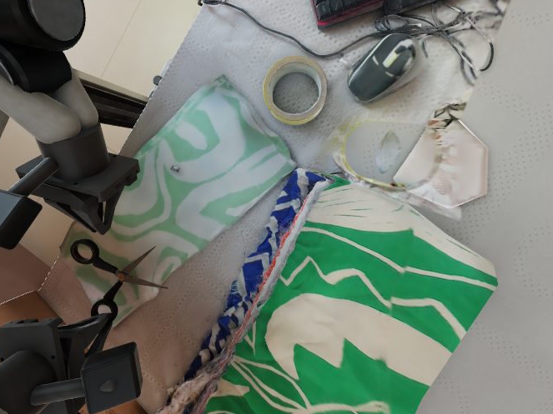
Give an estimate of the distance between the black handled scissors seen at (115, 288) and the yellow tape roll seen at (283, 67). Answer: 394 mm
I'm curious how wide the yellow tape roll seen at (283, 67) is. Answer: 102 mm
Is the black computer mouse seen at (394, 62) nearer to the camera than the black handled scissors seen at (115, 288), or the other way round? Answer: the black handled scissors
